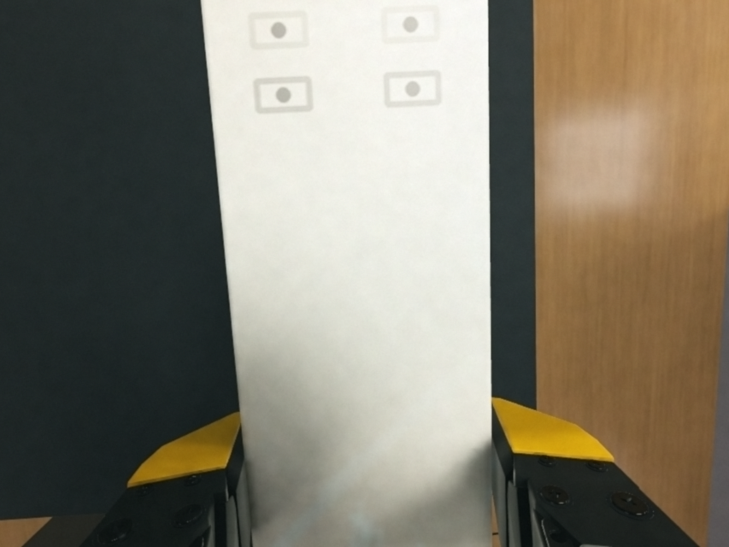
[request] What's the distance to the point at (458,466) from the camera position?
[reply] roughly 88 mm
[request] Would you say the point at (286,246) lies more than 40 mm from where the camera is? Answer yes or no.
[reply] yes
[request] How far into the scene is the point at (310,507), counting from the camera?
[reply] roughly 88 mm
[request] I'd like to know the distance between the point at (10,102) and the point at (288,116).
[reply] roughly 460 mm
[request] depth check: the point at (10,102) vs the point at (288,116), which is farther
[reply] the point at (10,102)
[request] How far away does the point at (122,244) sit from the point where this was shot?
[reply] roughly 376 mm
[request] What's the 3D distance the point at (122,244) to the point at (458,466)?
[reply] roughly 407 mm
[request] Distance of the point at (359,274) from the lens?
[reply] roughly 82 mm
